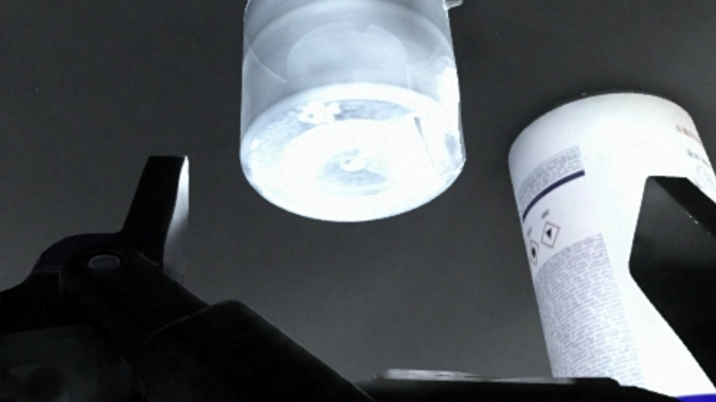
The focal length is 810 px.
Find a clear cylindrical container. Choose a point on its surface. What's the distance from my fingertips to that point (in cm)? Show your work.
Where the fingertips would meet: at (400, 180), depth ≈ 16.8 cm
Clear cylindrical container: at (340, 62), depth ≈ 19.3 cm
Ahead = object depth − fingertip depth = 19.3 − 16.8 = 2.5 cm
Right of the fingertips ≈ -1.0 cm
Down from the fingertips ≈ -2.5 cm
Total distance = √(ahead² + right² + down²) = √(2.5² + (-1.0)² + (-2.5)²) = 3.7 cm
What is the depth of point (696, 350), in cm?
13.2
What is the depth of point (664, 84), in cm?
25.6
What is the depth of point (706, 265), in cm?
13.0
